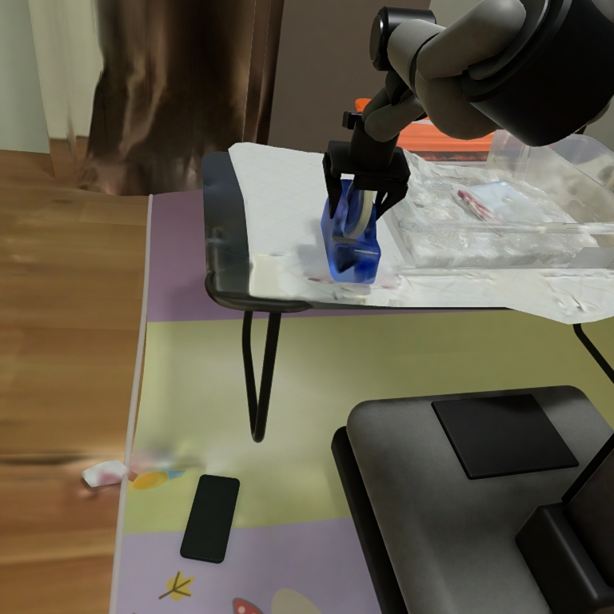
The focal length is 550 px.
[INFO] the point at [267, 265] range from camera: 79.8 cm
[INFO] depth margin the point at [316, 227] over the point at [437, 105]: 48.4 cm
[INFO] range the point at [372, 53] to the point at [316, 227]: 33.1 cm
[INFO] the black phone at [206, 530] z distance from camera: 89.4 cm
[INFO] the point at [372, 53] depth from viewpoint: 61.2 cm
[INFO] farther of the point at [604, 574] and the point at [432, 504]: The point at [432, 504]
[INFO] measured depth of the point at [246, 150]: 108.4 cm
